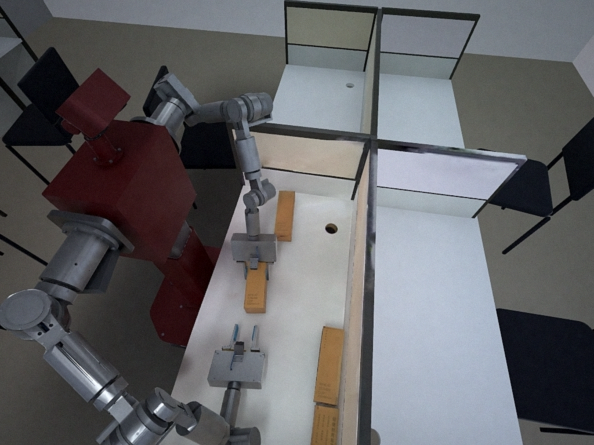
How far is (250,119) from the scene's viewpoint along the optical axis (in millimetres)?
819

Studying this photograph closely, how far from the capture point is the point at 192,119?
99.1cm

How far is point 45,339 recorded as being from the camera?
0.515 meters

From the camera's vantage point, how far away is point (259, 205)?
35.33 inches

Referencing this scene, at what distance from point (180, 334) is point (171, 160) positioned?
2.987 ft

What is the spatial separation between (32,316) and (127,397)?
0.719ft

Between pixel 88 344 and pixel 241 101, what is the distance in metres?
0.638

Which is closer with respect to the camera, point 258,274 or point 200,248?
point 258,274

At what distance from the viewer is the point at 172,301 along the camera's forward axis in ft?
4.810

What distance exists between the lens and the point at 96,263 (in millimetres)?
662

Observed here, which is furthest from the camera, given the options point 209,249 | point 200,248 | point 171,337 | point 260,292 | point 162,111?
point 209,249

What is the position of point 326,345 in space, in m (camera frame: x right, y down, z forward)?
(0.090, 0.378, 0.909)

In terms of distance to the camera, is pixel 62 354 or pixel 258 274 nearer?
pixel 62 354

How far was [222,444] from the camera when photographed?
0.628 meters

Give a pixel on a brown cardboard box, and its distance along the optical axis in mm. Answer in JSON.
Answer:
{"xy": [321, 427], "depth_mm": 794}

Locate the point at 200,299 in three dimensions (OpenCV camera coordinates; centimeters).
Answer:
(-44.3, 35.5, 136.0)

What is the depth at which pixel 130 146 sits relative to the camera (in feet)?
2.393

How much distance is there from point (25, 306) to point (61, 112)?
0.352 meters
